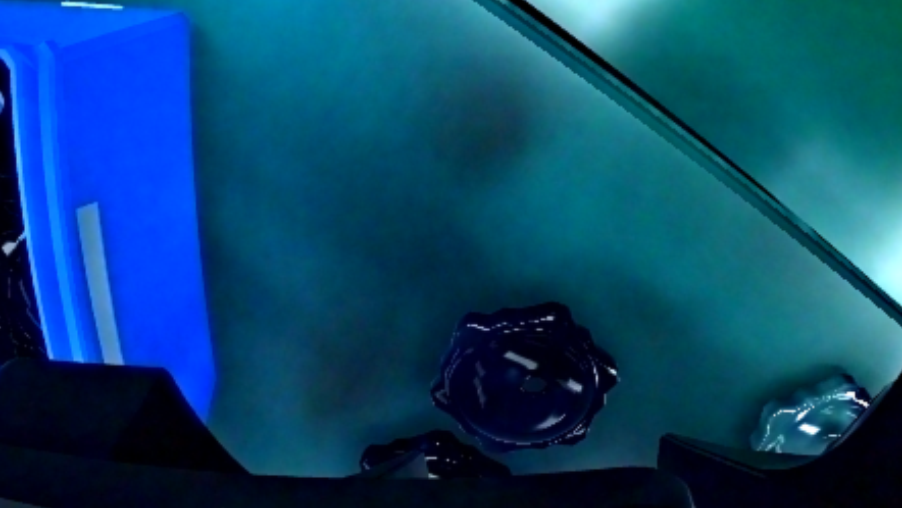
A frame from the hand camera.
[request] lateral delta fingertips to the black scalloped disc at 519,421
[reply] 0.5 centimeters left
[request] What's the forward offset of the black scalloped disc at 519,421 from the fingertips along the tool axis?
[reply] about 1.5 centimeters
